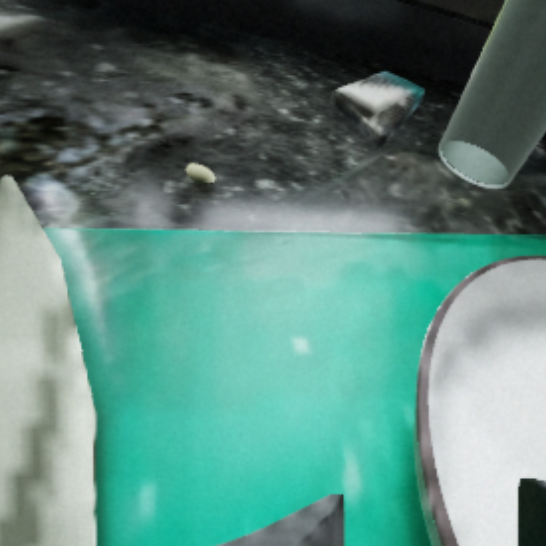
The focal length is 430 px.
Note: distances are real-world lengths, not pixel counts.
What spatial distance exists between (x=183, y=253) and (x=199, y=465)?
0.088 metres

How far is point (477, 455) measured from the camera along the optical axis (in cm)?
13.6

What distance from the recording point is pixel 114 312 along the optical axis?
0.558 ft

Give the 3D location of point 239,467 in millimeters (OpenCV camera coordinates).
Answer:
(-6, 60, 135)

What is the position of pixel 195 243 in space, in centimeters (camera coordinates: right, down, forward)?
(-2.5, -1.1, 19.8)

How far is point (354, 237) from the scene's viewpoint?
213 mm

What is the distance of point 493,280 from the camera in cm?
16.8

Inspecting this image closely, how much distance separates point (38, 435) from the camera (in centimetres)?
13.4

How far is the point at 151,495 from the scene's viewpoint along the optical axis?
12.9cm

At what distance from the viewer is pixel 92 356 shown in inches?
6.21

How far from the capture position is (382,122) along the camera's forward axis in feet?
0.942

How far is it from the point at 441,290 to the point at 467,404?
0.205ft
